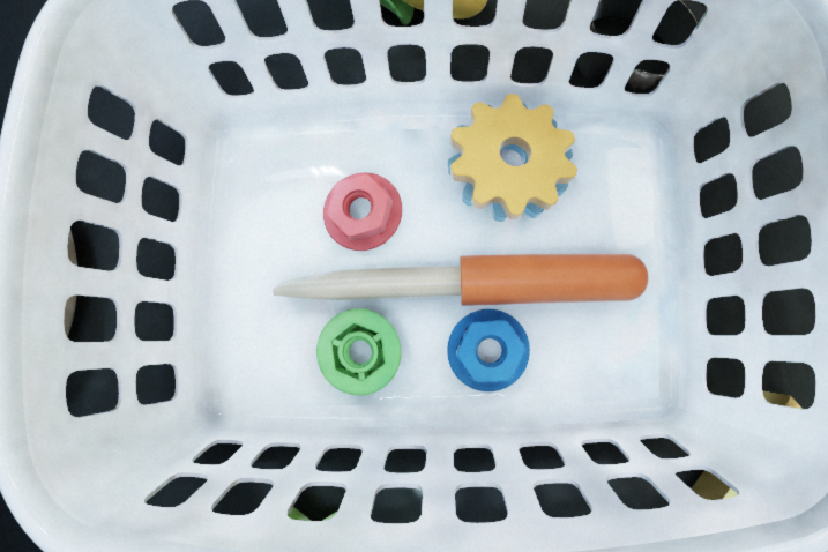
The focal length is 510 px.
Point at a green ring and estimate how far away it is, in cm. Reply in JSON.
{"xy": [335, 373], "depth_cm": 19.9}
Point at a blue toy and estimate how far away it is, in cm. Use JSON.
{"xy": [483, 379], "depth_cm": 20.2}
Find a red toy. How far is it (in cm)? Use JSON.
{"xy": [383, 229], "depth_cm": 20.8}
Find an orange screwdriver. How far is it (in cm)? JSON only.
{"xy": [529, 273], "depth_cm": 19.6}
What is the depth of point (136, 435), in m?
0.159
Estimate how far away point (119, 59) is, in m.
0.136
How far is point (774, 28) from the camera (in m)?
0.137
